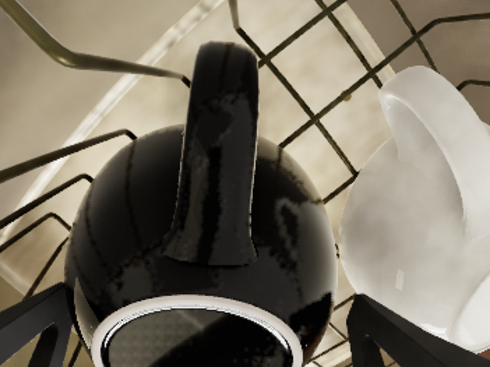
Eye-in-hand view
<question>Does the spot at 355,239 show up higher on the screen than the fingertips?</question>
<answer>Yes.</answer>
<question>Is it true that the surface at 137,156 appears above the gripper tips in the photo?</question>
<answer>Yes.</answer>
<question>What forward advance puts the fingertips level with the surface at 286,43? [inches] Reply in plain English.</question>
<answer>To be level with the surface at 286,43, the gripper must still advance 1.6 in.</answer>
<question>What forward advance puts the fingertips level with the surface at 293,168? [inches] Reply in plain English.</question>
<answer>To be level with the surface at 293,168, the gripper must still advance 0.9 in.</answer>
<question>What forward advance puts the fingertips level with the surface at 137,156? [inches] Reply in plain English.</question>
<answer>To be level with the surface at 137,156, the gripper must still advance 0.6 in.</answer>
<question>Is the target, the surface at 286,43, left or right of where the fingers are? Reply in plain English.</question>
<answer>To center on the surface at 286,43, the arm must translate right.</answer>
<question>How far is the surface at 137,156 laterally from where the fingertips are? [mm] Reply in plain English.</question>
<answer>I need to move sideways to line up with the surface at 137,156, and the move is 23 mm left.</answer>
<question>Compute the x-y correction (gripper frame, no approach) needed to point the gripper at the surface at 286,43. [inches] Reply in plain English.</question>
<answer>To line the gripper up with the surface at 286,43 in its own frame, it should move 1.0 in right and 3.2 in up.</answer>
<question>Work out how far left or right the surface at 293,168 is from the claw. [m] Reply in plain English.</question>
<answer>The left/right gap between the gripper fingers and the surface at 293,168 measures 0.027 m right.</answer>
